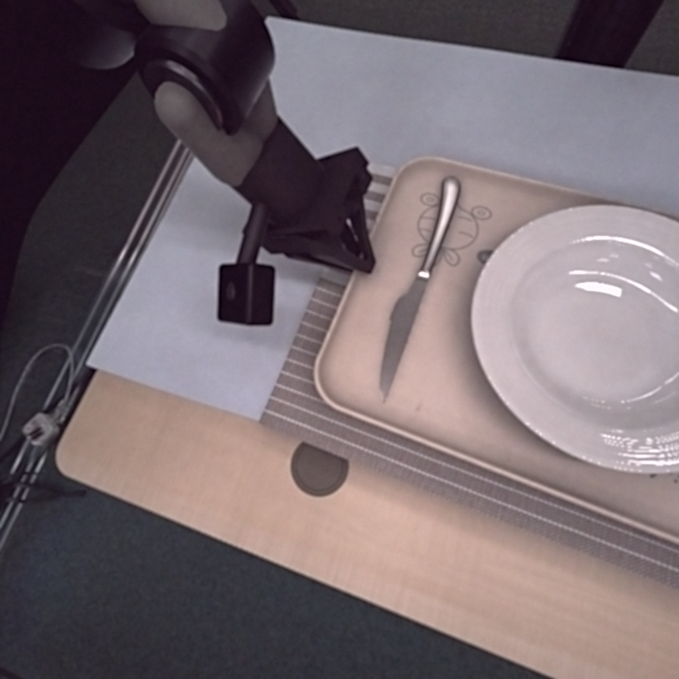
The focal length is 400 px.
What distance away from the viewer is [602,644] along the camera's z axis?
0.297 m

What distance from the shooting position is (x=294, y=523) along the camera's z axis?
344 millimetres

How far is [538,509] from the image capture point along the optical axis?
1.016 feet

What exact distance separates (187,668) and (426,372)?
3.093 ft

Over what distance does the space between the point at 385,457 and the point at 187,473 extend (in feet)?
0.604

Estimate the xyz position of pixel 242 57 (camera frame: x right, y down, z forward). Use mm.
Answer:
(-48, -139, 196)

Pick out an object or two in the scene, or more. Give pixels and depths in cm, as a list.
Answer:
- silver table knife [449, 192]: 37.7 cm

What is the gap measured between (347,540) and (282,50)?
0.566 m

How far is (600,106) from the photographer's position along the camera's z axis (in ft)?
1.415

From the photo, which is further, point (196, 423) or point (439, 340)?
point (196, 423)

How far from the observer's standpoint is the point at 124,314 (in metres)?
0.402

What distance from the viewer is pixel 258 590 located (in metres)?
0.888

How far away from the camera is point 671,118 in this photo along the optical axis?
0.418 meters

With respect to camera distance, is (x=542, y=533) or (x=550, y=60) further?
(x=550, y=60)

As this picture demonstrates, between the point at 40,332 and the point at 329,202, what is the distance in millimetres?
1244

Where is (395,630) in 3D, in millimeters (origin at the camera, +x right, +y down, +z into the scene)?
(119, 616, 839)

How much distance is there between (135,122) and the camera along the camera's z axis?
139.6 centimetres

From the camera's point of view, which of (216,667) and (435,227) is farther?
(216,667)
